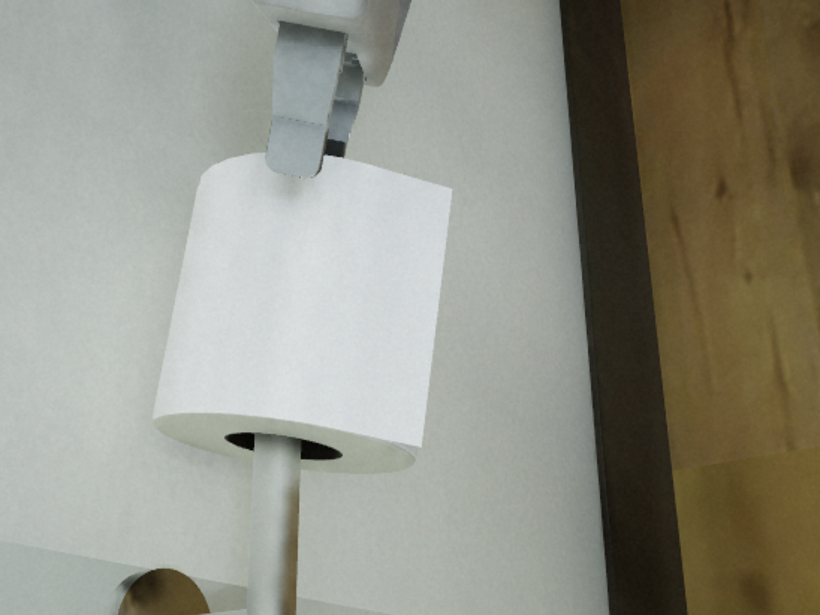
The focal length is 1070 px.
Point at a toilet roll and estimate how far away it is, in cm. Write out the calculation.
Location: (349, 325)
Opposite edges: (286, 436), (329, 155)
Apparent span = √((329 - 286)² + (436 - 155)²) = 284 px
Actual span ≈ 10.6 cm
Depth = focal length × actual span / apparent span = 1070 × 10.6 / 284 = 39.9 cm
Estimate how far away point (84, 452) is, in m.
0.421
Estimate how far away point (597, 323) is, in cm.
80.4
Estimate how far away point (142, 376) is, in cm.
45.4
